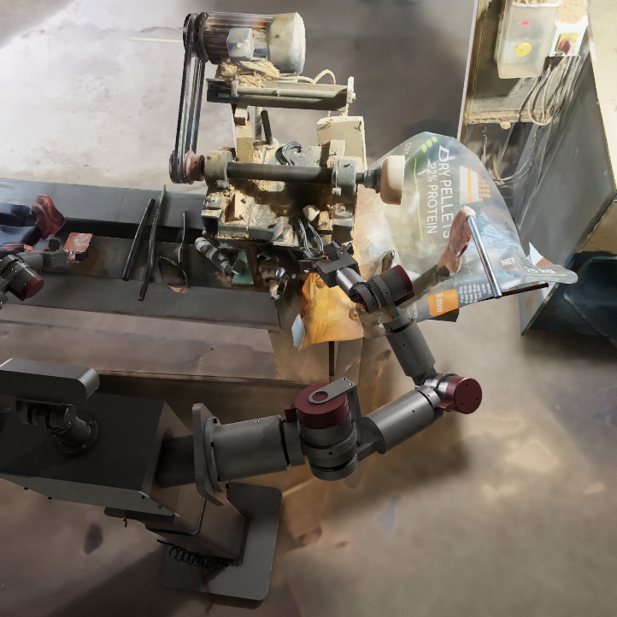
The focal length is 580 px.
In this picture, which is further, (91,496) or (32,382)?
(91,496)

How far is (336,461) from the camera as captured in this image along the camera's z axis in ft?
3.43

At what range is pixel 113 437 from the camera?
100.6 centimetres

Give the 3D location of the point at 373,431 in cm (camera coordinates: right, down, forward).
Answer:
(12.8, 24.2, 113.3)

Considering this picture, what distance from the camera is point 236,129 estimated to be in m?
1.58

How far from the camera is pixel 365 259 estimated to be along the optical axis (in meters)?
1.83

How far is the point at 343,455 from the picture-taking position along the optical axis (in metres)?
1.05

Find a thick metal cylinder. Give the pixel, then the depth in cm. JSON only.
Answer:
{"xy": [305, 177], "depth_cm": 157.5}

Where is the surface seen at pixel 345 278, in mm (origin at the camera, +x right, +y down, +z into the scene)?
(83, -67, 1282)

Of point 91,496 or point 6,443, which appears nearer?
point 6,443

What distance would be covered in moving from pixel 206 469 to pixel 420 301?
0.92 meters

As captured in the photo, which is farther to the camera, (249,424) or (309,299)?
(309,299)

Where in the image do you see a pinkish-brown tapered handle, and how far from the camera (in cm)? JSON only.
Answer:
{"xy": [459, 223], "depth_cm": 153.3}

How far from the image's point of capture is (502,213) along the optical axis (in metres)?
1.82

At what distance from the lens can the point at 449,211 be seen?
1.82m

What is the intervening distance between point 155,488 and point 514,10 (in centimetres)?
177.4

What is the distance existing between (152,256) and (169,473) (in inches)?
39.46

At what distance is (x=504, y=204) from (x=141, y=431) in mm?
1392

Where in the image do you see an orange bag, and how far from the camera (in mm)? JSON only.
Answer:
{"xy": [336, 310], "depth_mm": 1771}

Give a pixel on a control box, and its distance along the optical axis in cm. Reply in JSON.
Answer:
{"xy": [532, 38], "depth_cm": 192.5}

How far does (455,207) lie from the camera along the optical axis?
1.82m
